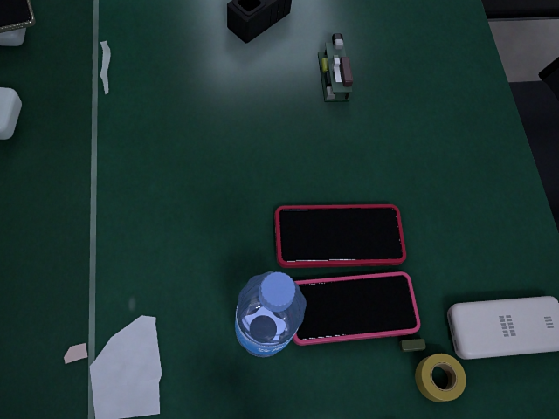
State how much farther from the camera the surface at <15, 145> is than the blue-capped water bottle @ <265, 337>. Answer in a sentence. The offset in depth of the surface at <15, 145> relative to the blue-capped water bottle @ <265, 337> is 0.208m.
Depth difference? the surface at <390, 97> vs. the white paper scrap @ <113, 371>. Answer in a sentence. Seen from the camera, the surface at <390, 97> lies further off than the white paper scrap @ <113, 371> by about 0.191m.
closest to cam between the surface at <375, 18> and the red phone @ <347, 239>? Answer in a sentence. Of the surface at <375, 18> and the red phone @ <347, 239>, nearest the camera position is the red phone @ <347, 239>.
